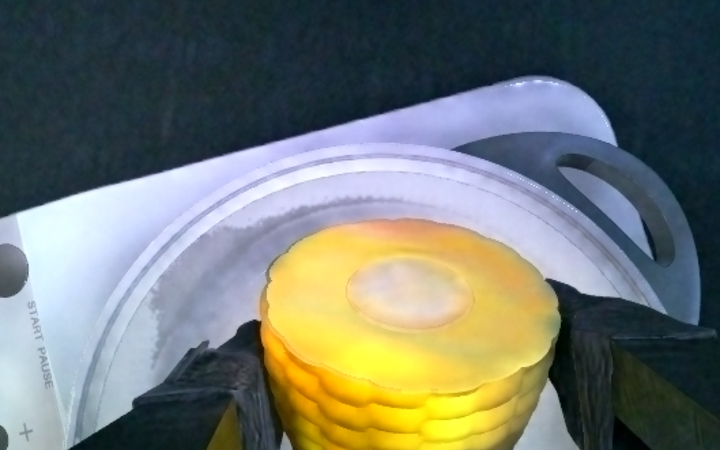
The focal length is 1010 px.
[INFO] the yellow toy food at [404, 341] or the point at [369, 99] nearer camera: yellow toy food at [404, 341]
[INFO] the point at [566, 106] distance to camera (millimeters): 247
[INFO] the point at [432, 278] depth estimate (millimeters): 134
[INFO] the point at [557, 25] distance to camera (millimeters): 284
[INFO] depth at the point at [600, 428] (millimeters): 123
